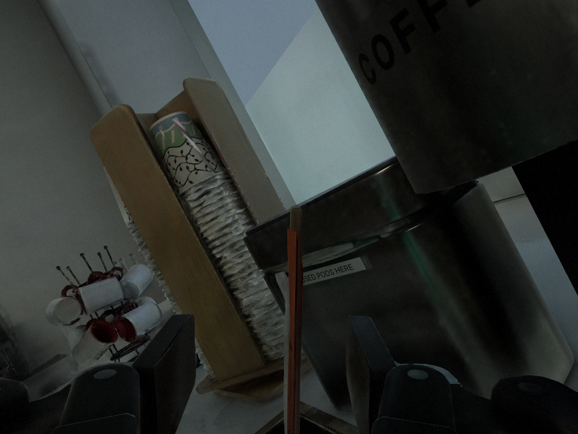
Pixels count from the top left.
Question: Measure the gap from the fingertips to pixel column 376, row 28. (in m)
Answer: 0.103 meters

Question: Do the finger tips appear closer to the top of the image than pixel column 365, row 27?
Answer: no

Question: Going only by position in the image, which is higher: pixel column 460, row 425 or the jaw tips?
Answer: the jaw tips

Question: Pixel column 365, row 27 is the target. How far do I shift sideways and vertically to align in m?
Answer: 0.030 meters right, 0.097 meters up

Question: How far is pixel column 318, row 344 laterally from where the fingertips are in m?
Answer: 0.035 meters right

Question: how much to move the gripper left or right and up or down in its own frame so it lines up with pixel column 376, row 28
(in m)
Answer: 0.033 meters right, 0.096 meters up

